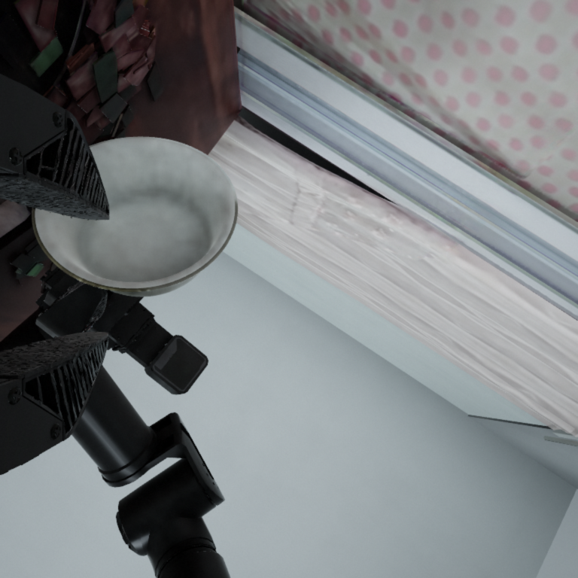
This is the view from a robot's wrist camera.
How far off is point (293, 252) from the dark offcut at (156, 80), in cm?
100.9 centimeters

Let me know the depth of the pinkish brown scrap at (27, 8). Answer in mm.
389 millimeters

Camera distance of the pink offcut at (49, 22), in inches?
16.3 inches

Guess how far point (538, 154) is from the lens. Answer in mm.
737 millimeters

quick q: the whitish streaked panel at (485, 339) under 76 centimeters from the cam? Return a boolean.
false

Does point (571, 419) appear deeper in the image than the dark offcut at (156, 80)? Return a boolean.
true

